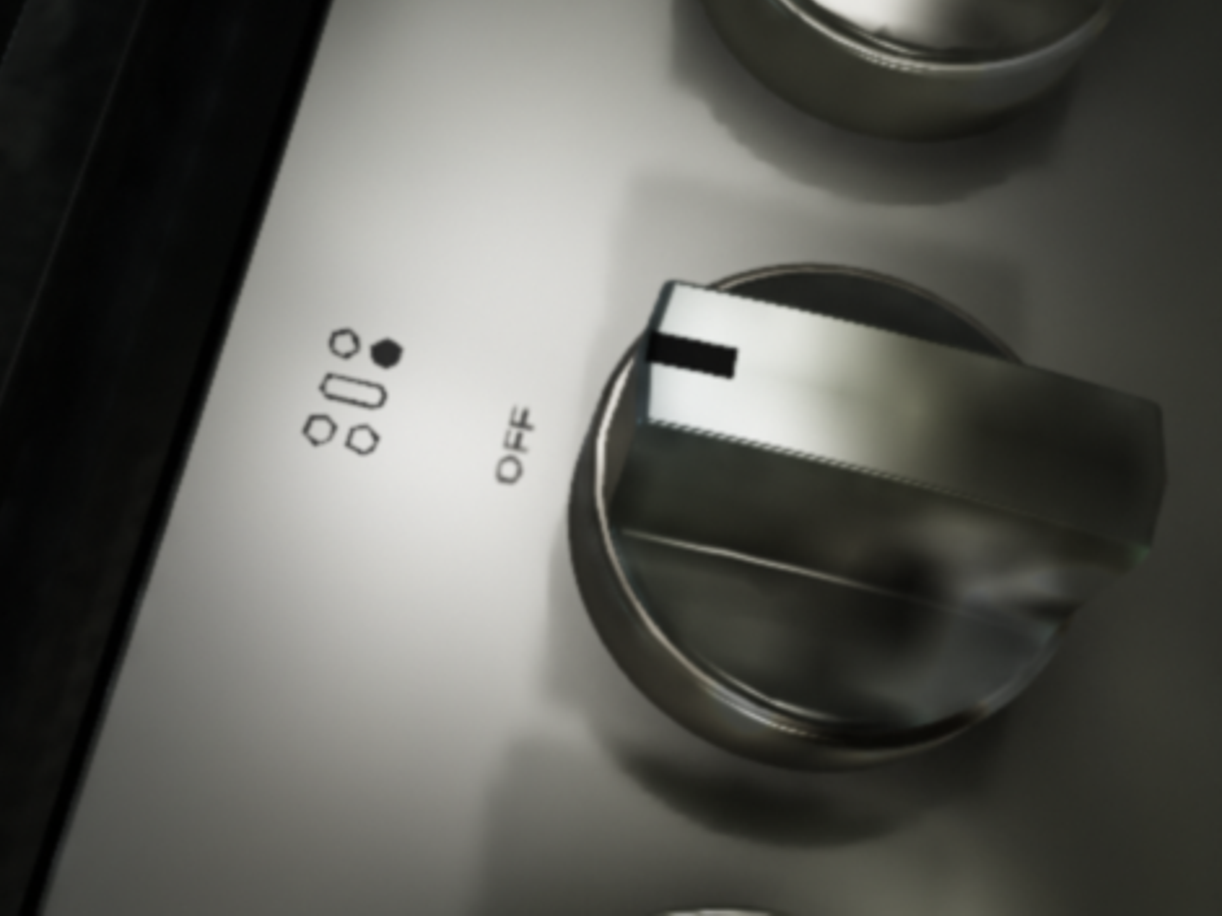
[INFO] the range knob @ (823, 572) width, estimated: 2.0 in.
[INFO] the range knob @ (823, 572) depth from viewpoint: 6.5 in.
